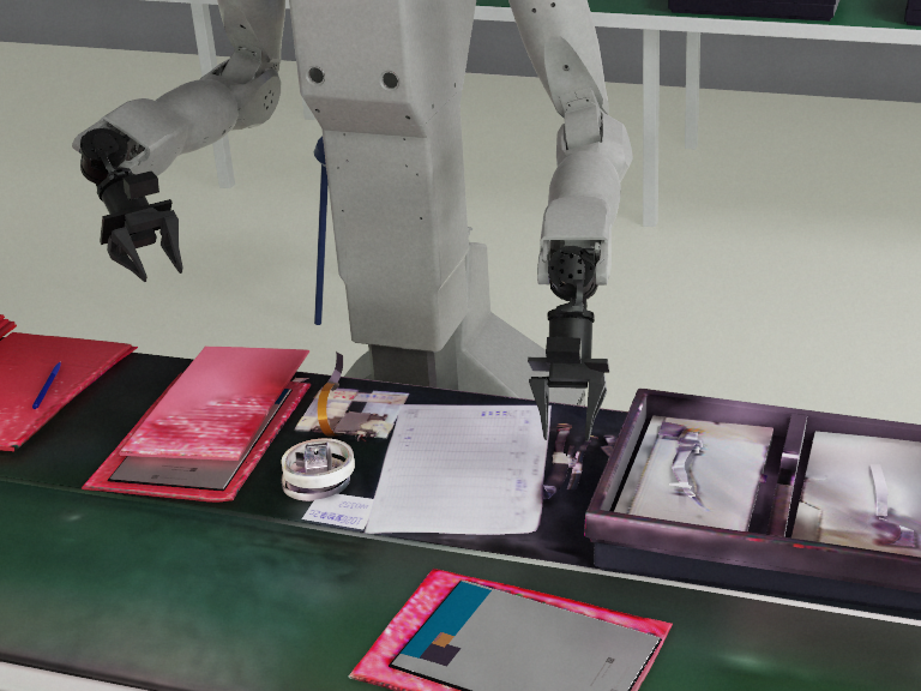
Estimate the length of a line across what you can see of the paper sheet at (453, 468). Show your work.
Physical size ≈ 21.1 cm
Edge pixels: (381, 468), (544, 470)
Size in pixels = √((544 - 381)² + (470 - 468)²) = 163 px
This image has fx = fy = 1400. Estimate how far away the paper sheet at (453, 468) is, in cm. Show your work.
Depth = focal length · physical size / size in pixels = 1400 · 21.1 / 163 = 181.2 cm
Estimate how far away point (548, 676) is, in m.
1.463
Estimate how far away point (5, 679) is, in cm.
148.2
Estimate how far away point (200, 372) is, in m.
2.007
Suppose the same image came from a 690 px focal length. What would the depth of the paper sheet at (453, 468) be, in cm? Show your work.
Depth = focal length · physical size / size in pixels = 690 · 21.1 / 163 = 89.3 cm
